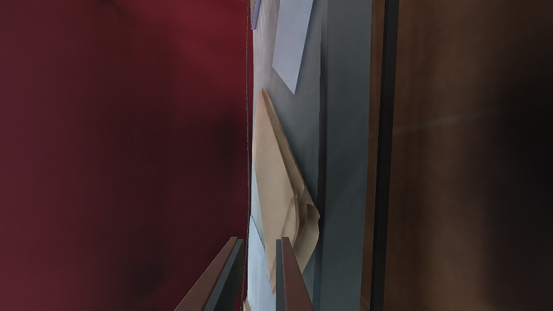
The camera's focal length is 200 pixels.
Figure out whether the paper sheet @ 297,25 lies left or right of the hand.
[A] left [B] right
B
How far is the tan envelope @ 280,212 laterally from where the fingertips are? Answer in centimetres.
1.2 cm to the right
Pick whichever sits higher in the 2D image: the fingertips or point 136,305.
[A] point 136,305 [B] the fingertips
B
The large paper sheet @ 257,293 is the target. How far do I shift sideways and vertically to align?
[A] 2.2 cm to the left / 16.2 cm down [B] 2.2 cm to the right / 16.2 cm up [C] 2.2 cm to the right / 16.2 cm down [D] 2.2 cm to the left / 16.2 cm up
A
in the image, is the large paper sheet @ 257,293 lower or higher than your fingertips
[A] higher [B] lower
B
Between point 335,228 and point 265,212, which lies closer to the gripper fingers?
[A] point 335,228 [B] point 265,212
A
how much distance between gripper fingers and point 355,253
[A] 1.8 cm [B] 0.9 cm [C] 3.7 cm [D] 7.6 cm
D
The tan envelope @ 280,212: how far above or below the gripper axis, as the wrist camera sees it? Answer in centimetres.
1.5 cm up
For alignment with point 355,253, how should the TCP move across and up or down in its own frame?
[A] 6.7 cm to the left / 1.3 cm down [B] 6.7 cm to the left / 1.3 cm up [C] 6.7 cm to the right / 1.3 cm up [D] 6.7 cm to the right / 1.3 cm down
D
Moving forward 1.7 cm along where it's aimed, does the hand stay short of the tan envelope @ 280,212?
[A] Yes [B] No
A
